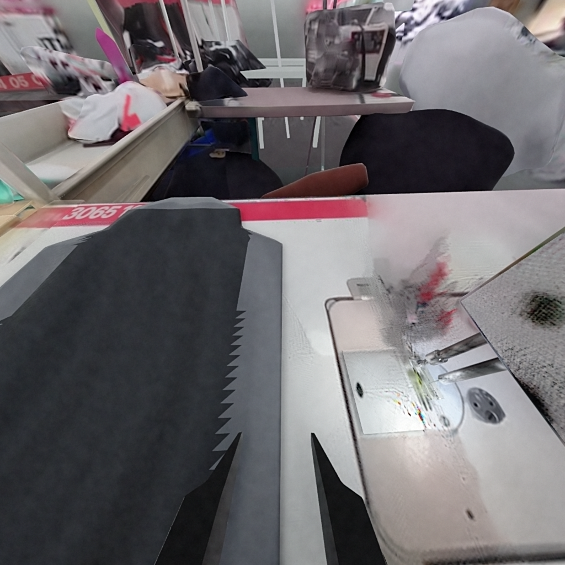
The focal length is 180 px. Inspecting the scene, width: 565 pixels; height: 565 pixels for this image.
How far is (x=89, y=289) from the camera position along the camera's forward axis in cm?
21.3

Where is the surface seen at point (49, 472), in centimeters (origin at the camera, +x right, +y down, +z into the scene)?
(-15.8, 12.9, 12.1)

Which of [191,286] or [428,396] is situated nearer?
[428,396]

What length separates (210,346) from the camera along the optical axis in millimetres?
171

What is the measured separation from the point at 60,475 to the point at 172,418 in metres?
0.071

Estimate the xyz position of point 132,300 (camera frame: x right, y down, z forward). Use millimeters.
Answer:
(-172, 20, 204)

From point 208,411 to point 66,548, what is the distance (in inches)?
3.66

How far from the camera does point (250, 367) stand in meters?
0.162

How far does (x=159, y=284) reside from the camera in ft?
0.715

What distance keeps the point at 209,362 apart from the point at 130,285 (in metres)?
0.147

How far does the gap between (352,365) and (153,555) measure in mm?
171

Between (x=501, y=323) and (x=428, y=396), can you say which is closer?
(x=501, y=323)

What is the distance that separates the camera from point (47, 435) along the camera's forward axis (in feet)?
0.437

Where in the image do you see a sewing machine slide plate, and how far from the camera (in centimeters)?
[394, 411], 14.5 centimeters

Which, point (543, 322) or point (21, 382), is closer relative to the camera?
point (543, 322)

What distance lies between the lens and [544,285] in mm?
63

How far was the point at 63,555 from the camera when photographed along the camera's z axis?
0.102 meters

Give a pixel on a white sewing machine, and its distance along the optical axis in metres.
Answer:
(515, 318), 0.071 metres

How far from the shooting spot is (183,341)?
0.175 metres
